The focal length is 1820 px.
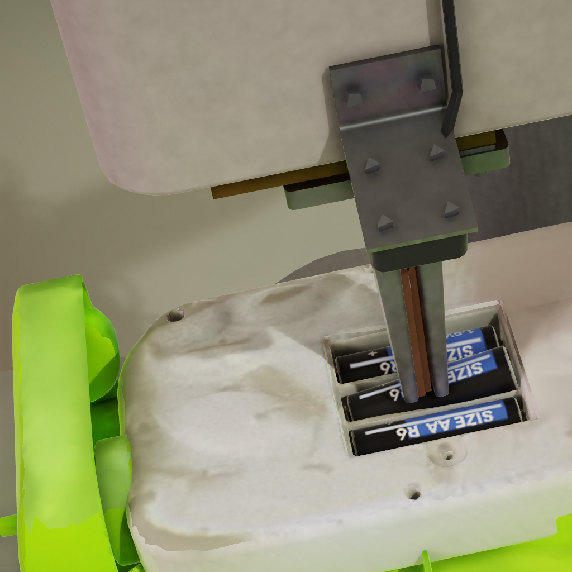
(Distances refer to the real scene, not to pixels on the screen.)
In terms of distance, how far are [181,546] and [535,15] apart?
6.95 inches

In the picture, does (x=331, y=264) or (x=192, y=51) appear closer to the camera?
(x=192, y=51)

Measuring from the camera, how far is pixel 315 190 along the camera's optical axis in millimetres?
467

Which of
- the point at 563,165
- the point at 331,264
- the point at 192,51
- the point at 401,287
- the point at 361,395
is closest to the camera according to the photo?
the point at 192,51

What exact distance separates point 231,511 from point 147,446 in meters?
0.038

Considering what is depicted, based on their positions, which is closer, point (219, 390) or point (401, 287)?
point (401, 287)

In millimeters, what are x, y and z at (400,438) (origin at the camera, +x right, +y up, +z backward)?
(33, -44, -524)

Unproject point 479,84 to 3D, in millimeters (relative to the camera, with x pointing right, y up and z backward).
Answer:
(48, 50, -448)

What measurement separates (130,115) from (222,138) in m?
0.024

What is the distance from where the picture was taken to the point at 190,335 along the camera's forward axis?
560 mm

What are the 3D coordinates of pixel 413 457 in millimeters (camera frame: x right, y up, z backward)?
(36, -48, -513)

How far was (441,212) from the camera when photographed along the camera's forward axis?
43.4 centimetres

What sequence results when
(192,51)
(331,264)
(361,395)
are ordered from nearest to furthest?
(192,51), (361,395), (331,264)

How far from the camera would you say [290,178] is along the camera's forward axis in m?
0.465

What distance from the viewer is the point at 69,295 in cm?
56.4

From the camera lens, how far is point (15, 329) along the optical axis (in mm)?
564

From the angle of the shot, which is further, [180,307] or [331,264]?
[331,264]

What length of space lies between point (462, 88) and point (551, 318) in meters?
0.123

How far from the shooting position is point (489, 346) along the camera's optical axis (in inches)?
21.49

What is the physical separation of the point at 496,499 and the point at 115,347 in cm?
14.3

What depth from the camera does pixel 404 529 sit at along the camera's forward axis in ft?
1.660

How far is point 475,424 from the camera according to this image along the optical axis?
0.524 meters

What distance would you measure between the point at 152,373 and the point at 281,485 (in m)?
0.063
